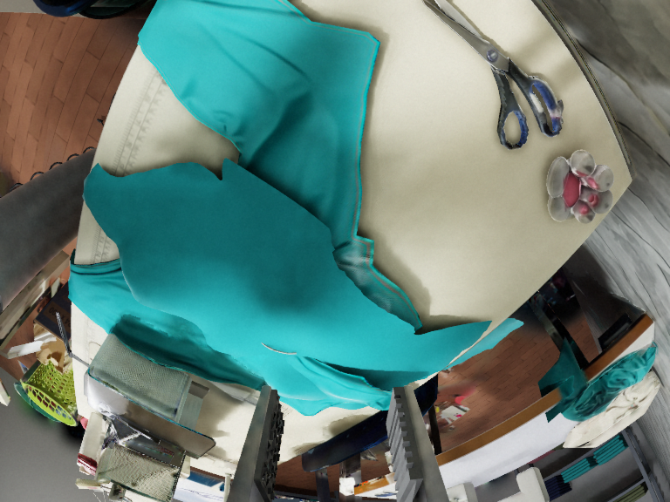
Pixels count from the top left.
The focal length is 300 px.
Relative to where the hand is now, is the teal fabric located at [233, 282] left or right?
left
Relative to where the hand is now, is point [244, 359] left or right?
left
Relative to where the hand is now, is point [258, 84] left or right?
left
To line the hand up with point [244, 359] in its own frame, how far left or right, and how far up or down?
12.1 cm left, 18.1 cm down
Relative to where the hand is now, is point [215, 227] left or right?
left
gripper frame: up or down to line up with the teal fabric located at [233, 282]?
down
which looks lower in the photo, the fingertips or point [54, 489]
point [54, 489]
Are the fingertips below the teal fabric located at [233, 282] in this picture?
yes
